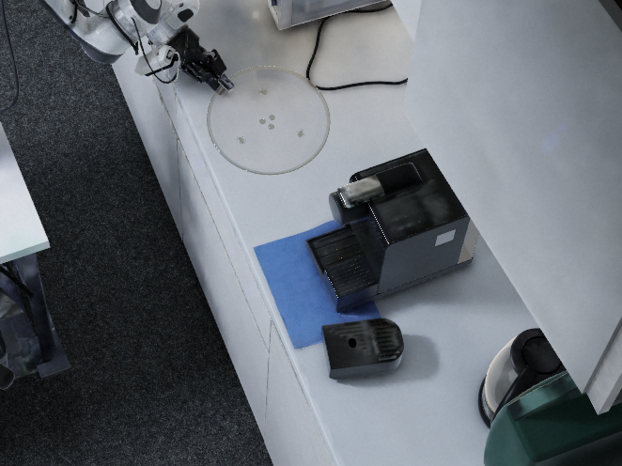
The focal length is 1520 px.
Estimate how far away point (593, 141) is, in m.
1.980
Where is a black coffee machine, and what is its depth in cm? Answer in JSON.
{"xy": [369, 260], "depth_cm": 306.9}
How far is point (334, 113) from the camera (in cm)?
334.5
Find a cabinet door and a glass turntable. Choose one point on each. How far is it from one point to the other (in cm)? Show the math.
Cabinet door: at (592, 120), depth ≈ 195.9 cm
Glass turntable: at (280, 123), depth ≈ 330.9 cm
Difference in the image plane ≈ 46.2 cm
Depth difference = 330.9 - 195.9 = 135.0 cm
Total distance = √(difference in the image plane² + depth difference²) = √(46.2² + 135.0²) = 142.7 cm
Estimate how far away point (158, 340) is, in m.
4.023
